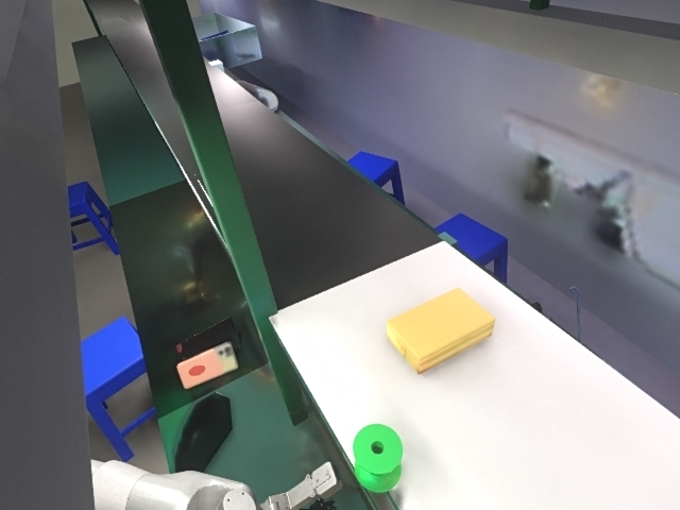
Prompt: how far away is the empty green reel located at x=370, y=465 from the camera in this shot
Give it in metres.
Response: Measured from the camera, the empty green reel located at x=370, y=465 is 0.561 metres away.

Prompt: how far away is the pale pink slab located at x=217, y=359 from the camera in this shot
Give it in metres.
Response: Measured from the camera, the pale pink slab located at x=217, y=359 is 1.294 metres away.

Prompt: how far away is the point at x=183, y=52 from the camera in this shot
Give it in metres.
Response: Measured from the camera, the point at x=183, y=52 is 0.514 metres away.

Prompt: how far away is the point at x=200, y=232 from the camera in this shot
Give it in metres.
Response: Measured from the camera, the point at x=200, y=232 is 1.876 metres away.

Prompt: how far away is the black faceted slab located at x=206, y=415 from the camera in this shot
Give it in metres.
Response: Measured from the camera, the black faceted slab located at x=206, y=415 is 1.173 metres away.

